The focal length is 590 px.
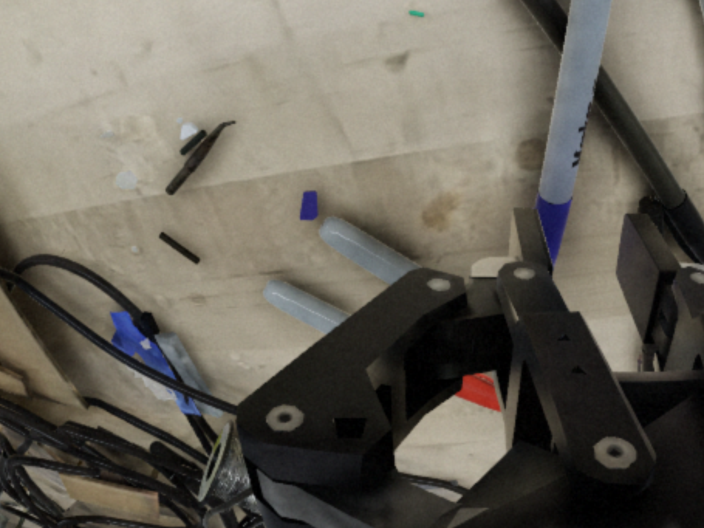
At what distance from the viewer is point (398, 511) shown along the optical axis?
0.262ft

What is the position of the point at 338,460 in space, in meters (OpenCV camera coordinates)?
(-0.003, 0.028, 0.081)

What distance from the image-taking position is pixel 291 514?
8.9 cm

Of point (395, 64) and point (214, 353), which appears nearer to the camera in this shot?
point (395, 64)

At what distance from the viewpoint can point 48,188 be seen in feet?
0.783

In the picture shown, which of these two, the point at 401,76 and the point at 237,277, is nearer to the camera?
the point at 401,76

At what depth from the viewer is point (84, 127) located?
212mm

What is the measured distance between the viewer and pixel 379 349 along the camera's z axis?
10.1 centimetres

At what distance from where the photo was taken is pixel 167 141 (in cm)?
20.9

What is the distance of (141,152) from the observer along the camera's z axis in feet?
0.704

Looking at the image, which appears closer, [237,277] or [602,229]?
[602,229]

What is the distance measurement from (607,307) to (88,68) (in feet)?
0.731

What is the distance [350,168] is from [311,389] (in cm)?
12.1

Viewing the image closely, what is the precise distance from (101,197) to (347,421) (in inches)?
7.44

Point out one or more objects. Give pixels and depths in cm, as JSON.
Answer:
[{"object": "marker", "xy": [574, 118], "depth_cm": 15.2}]

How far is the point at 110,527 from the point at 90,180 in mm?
378

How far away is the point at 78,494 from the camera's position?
0.369 meters

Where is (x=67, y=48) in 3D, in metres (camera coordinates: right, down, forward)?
(-0.108, -0.073, 0.190)
